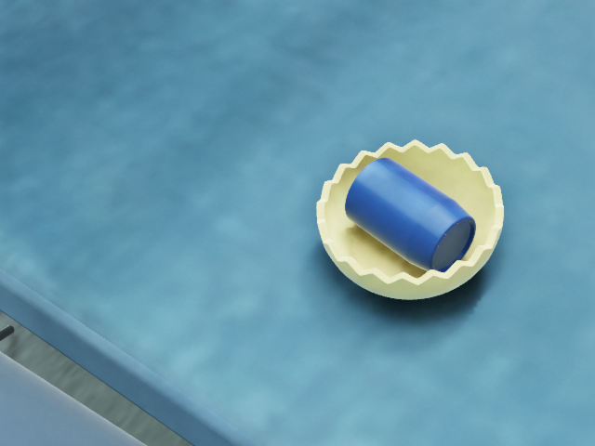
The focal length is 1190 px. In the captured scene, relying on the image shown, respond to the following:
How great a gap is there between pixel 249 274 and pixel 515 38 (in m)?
0.118

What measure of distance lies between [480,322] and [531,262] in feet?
0.077

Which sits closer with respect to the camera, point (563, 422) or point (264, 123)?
point (563, 422)

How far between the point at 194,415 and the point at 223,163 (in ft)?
0.266

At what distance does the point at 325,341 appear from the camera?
0.974ft

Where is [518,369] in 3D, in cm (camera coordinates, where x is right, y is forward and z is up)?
(5.3, 28.6, -3.5)

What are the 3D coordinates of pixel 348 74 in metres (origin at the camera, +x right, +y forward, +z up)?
(0.015, 0.362, 0.045)

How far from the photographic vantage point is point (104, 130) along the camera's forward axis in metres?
0.356

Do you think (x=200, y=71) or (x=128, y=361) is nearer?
(x=128, y=361)

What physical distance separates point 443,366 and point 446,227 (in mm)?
34

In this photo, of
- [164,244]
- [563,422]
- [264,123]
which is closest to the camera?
[563,422]

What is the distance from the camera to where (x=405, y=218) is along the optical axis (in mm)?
291

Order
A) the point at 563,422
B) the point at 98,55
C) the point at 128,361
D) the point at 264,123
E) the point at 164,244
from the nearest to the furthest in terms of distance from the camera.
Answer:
the point at 563,422
the point at 128,361
the point at 164,244
the point at 264,123
the point at 98,55

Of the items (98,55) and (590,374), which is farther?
(98,55)

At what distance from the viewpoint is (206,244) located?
12.68 inches

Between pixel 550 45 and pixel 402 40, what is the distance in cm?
4.5

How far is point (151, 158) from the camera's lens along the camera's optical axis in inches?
13.64

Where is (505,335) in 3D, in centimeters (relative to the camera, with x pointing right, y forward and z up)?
(5.1, 29.2, -2.8)

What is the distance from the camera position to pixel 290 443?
279mm

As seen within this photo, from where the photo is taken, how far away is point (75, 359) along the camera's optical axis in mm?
328

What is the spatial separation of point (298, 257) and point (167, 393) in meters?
0.050

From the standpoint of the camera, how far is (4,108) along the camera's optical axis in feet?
1.207

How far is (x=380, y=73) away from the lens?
36.1 centimetres
